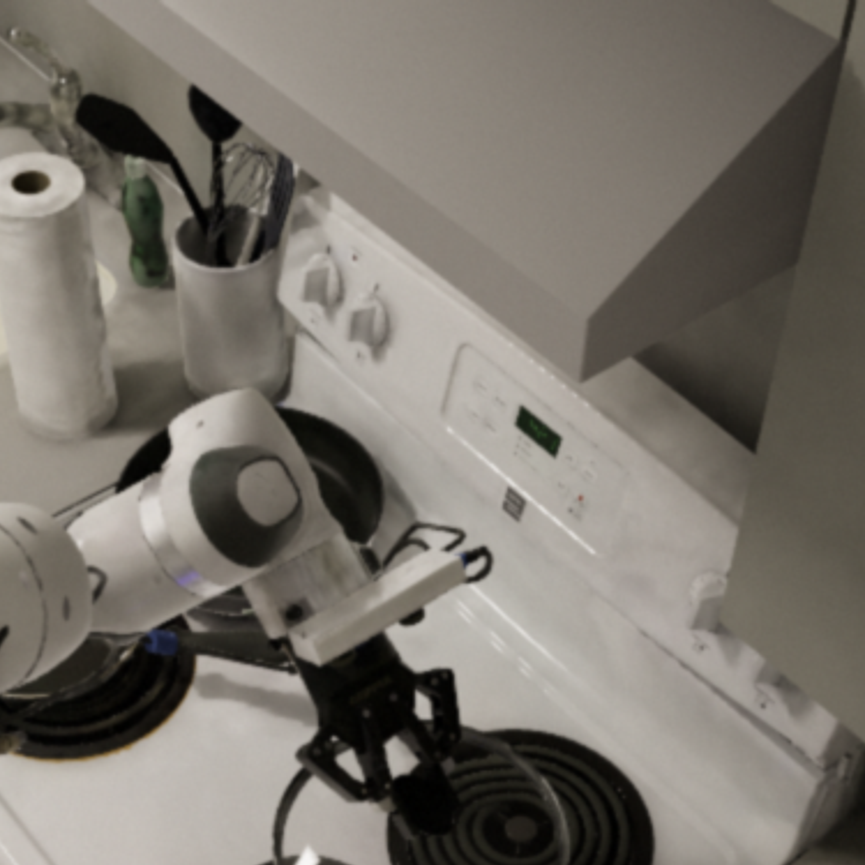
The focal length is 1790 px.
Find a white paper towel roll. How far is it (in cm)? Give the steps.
Position in the image: (51, 187)
Endpoints: (25, 152), (73, 437)
Apparent size = sqrt((73 - 25)^2 + (437 - 152)^2) = 289 px
Real size ≈ 30.5 cm
Distance = focal length * real size / apparent size = 1790 * 30.5 / 289 = 188.9 cm
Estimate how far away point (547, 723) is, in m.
1.680
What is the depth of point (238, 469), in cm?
121.6
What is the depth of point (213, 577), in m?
1.227
